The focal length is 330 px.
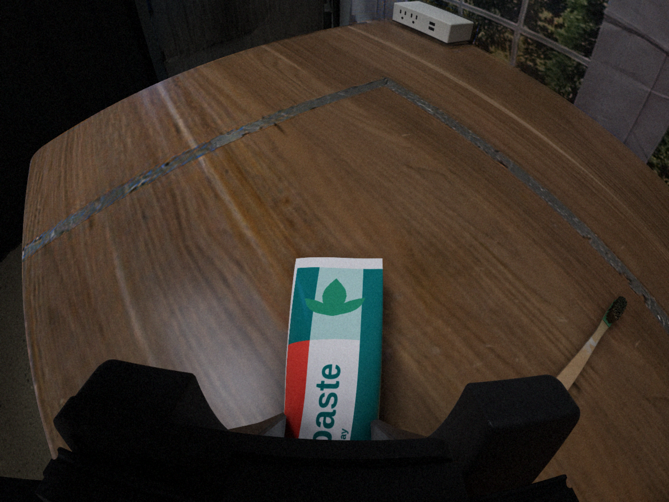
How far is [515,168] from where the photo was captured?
29.5 centimetres

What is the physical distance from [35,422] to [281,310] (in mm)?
1436

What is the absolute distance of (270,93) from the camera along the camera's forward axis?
0.36 m

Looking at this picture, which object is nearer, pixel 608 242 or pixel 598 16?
pixel 608 242

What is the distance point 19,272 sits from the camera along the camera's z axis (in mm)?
1172

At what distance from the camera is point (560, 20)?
0.33 meters

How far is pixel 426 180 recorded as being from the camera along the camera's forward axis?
280 mm

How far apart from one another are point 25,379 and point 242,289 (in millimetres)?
1498

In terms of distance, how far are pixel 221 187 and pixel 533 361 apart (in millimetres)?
279

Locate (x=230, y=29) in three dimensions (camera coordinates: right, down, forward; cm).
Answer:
(-52.4, -111.5, 135.6)

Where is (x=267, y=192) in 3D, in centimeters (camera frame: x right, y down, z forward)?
(-5.5, -4.8, 26.9)

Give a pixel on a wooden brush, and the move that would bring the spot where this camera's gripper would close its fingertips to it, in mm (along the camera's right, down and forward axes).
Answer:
(613,311), offset (217, -36, 42)

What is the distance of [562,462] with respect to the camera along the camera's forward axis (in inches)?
5.85

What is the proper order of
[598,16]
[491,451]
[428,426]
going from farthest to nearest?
1. [598,16]
2. [428,426]
3. [491,451]

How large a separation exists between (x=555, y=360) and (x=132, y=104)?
547mm

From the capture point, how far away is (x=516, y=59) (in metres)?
0.45

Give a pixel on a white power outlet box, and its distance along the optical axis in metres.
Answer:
(441, 29), 0.464 metres

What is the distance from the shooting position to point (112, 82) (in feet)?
3.72

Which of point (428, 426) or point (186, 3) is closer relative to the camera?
point (428, 426)
